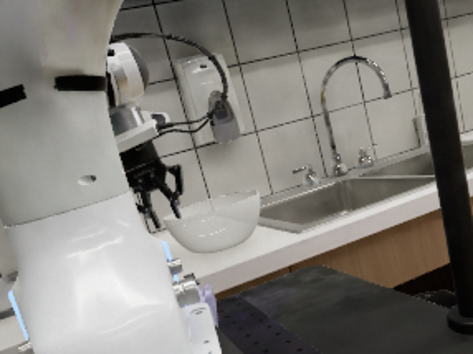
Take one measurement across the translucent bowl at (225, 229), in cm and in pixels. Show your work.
True span ≈ 17.3 cm
Edge pixels: (172, 235), (259, 214)
Span in the image = √((259 − 172)² + (235 − 214)²) = 89 px
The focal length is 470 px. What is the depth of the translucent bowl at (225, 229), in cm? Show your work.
Distance from the camera = focal length × true span / span in the image = 470 × 17.3 / 89 = 91.4 cm
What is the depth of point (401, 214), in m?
0.910
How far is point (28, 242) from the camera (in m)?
0.367
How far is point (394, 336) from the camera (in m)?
0.450
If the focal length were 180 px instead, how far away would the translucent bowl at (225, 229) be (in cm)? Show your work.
Distance from the camera = focal length × true span / span in the image = 180 × 17.3 / 89 = 35.0 cm
